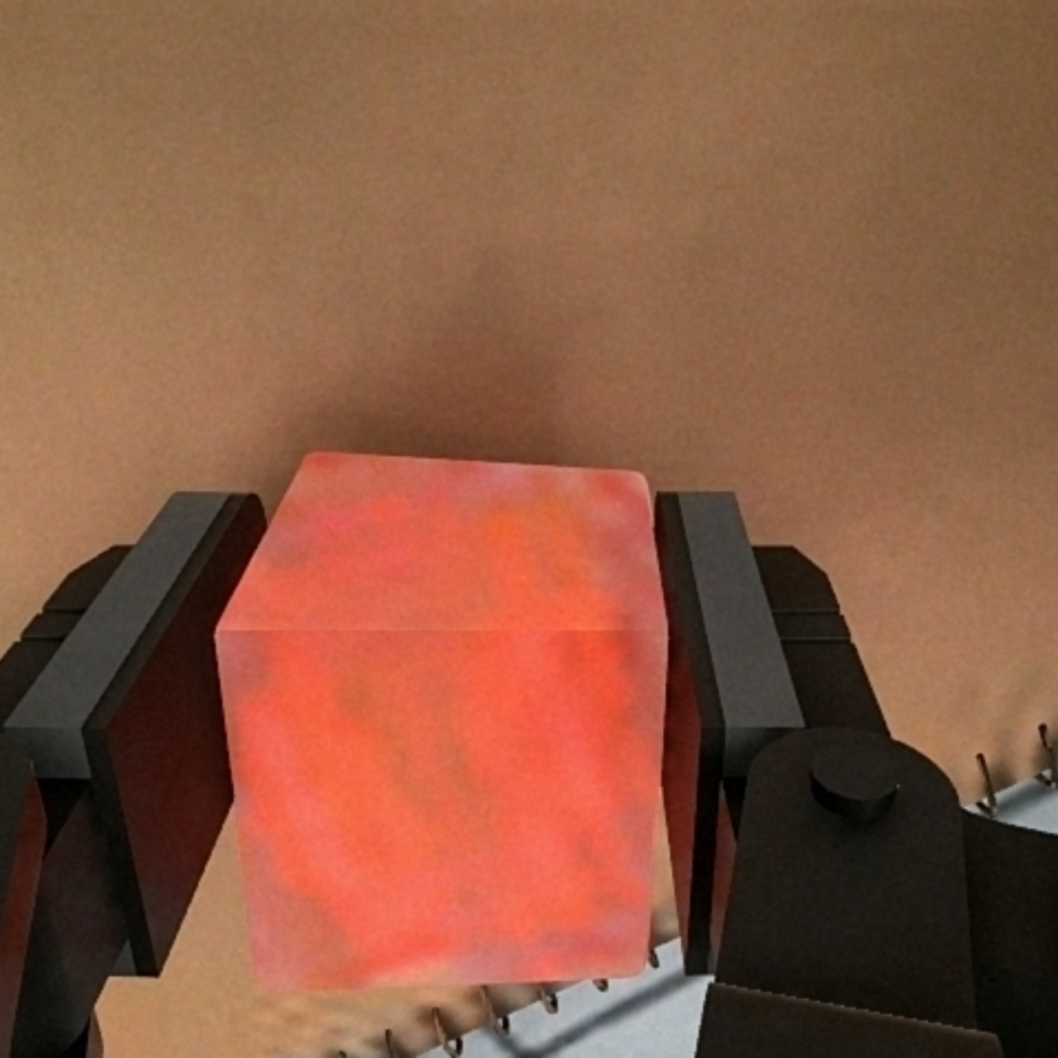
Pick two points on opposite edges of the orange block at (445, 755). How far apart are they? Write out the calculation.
True size ≈ 4.9 cm
Endpoints: (434, 458), (454, 985)
Apparent size = √((454 - 434)² + (985 - 458)²) = 527 px
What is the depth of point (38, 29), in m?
0.115
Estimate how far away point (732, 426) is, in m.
0.134
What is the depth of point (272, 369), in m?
0.131
